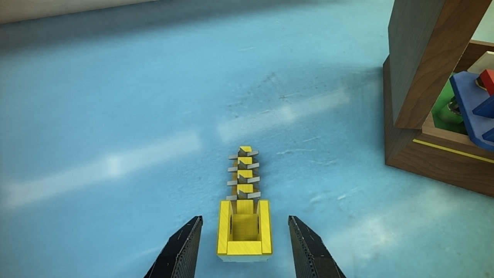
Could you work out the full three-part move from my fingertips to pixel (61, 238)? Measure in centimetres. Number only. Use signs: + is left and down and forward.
[12.1, 3.5, 1.3]

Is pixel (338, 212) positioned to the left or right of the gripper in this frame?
right

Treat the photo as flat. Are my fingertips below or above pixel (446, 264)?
Above

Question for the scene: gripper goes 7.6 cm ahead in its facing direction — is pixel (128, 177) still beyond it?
No

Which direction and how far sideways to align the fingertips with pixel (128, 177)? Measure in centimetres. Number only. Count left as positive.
9.2

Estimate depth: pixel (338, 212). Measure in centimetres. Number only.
13.7

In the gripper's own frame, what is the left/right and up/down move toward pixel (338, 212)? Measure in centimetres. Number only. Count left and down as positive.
[-6.5, 2.8]

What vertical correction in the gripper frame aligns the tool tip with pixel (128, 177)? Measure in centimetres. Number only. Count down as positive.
1.6

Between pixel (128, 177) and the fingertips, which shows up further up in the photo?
Pixel (128, 177)

